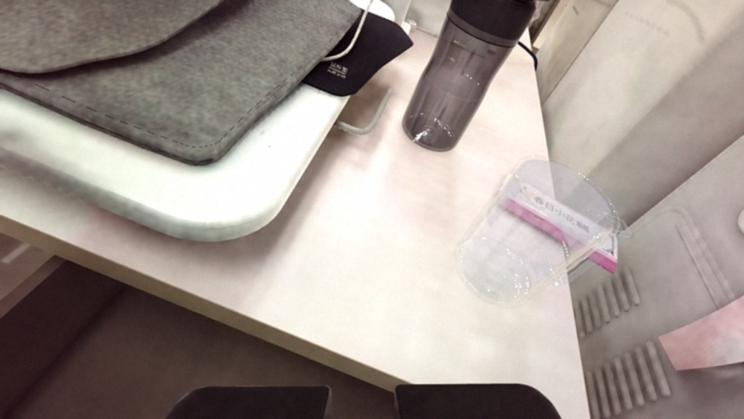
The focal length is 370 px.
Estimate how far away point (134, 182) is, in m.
0.20
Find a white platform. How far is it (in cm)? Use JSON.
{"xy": [94, 169], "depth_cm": 19.5}
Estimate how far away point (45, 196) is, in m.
0.24
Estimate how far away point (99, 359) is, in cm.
33.2
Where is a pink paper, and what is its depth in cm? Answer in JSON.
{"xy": [692, 346], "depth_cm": 28.1}
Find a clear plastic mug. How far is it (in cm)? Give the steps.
Location: (501, 259)
Edges: (462, 282), (594, 183)
Size in pixels = sqrt((594 - 462)^2 + (282 - 183)^2) = 165 px
Actual size: about 11.9 cm
Depth = focal length * actual size / size in pixels = 370 * 11.9 / 165 = 26.7 cm
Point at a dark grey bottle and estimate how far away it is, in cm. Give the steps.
Location: (441, 100)
Edges: (426, 149), (481, 30)
Size in pixels = sqrt((481 - 426)^2 + (149 - 30)^2) = 131 px
Actual size: about 12.6 cm
Depth = focal length * actual size / size in pixels = 370 * 12.6 / 131 = 35.6 cm
